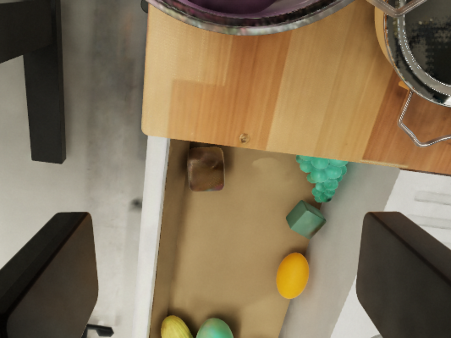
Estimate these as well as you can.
<question>How wide must the gripper open to fit around the green block at (306,214) in m?</question>
<answer>Somewhere near 0.030 m.</answer>
<question>How wide must the gripper open to fit around the brown cube at (204,162) in m?</question>
<answer>Looks like 0.029 m.</answer>
<question>How wide do my fingers need to spread to hold the egg-shaped toy at (290,285) in m?</question>
<answer>That'd be about 0.030 m.</answer>
<question>Determine the length of the egg-shaped toy at (290,285). (Unit: m)</question>
<answer>Best guess, 0.048 m.</answer>
<question>Estimate the camera's range to the green block at (306,214). (Unit: m)</question>
<answer>0.337 m from the camera.</answer>
